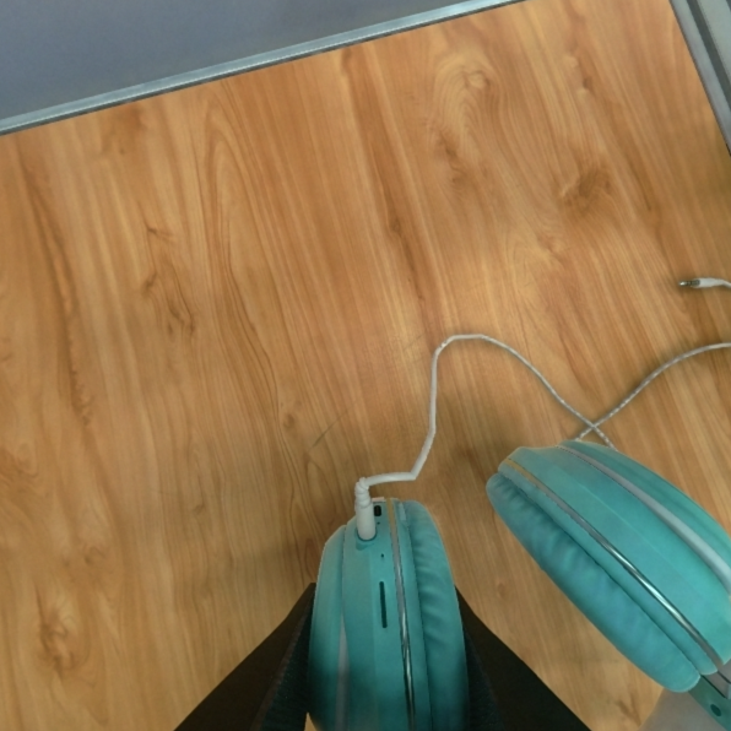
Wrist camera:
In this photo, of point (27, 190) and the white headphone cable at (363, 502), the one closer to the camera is the white headphone cable at (363, 502).
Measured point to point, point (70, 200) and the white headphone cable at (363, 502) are three hundred one millimetres apart.
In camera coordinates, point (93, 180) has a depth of two hundred twenty-six millimetres.
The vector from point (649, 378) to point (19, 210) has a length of four hundred sixty-eight millimetres.
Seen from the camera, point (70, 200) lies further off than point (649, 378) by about thirty-two millimetres.
